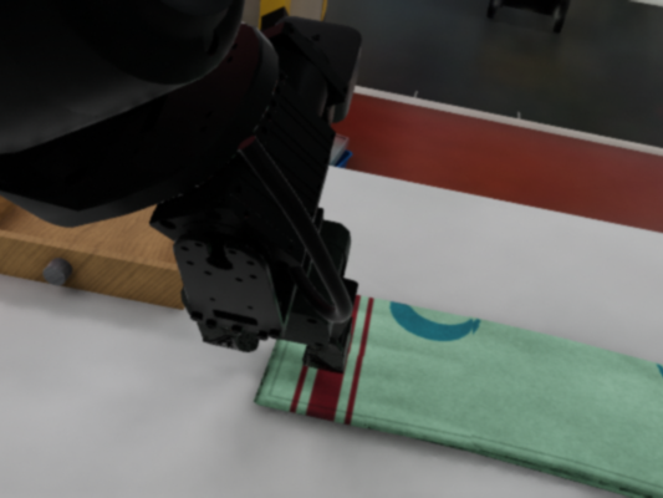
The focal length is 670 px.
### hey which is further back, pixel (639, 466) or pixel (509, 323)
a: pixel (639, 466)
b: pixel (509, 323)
b: pixel (509, 323)

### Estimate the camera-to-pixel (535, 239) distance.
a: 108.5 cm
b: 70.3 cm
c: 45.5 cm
b: 70.3 cm

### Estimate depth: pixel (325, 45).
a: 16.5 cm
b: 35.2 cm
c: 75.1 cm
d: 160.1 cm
b: 35.2 cm

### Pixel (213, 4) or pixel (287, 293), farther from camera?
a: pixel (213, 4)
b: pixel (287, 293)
b: pixel (287, 293)

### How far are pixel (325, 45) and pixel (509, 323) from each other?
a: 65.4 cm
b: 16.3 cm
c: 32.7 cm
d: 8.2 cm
c: 32.7 cm

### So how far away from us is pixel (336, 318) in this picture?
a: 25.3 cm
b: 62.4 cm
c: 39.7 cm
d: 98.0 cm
a: 25.3 cm

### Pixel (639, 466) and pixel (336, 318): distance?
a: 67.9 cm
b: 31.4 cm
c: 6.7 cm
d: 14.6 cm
b: 31.4 cm

